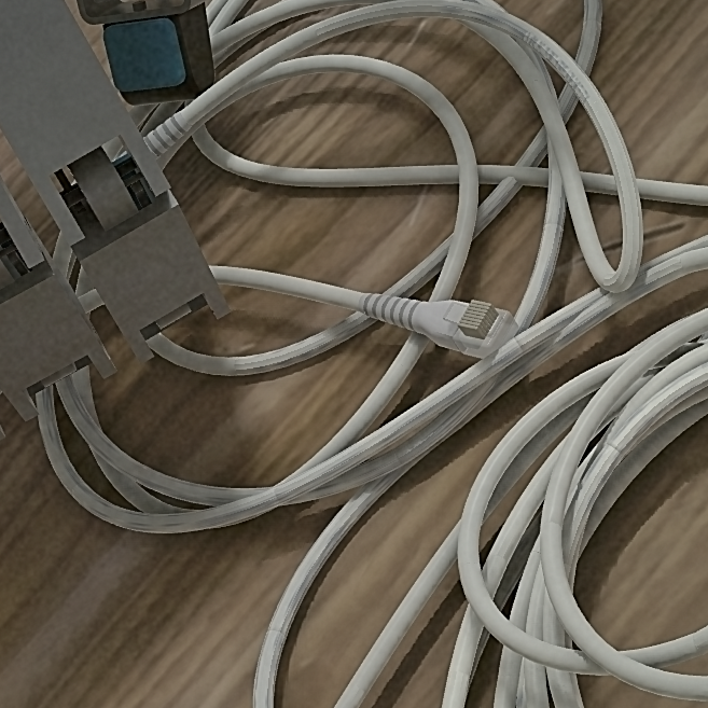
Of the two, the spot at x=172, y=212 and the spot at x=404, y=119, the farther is the spot at x=404, y=119.
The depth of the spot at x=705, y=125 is 56.8 centimetres.
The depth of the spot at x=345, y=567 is 54.7 centimetres.
